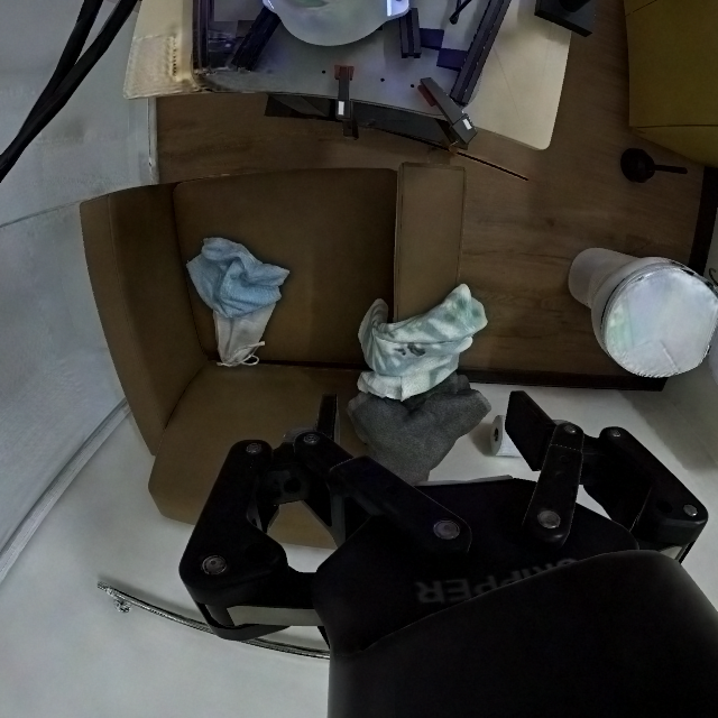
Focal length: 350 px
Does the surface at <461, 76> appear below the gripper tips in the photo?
No.

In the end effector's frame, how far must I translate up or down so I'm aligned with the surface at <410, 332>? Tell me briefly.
Move 0.073 m down.

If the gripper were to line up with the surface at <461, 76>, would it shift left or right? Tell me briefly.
The answer is right.

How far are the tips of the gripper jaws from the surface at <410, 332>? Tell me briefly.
approx 0.418 m

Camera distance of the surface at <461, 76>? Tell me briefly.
0.335 m or so.

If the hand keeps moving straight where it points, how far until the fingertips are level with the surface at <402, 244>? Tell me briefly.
Looks like 0.403 m.

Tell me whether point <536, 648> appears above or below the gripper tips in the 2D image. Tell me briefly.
Point <536, 648> appears below the gripper tips in the 2D image.

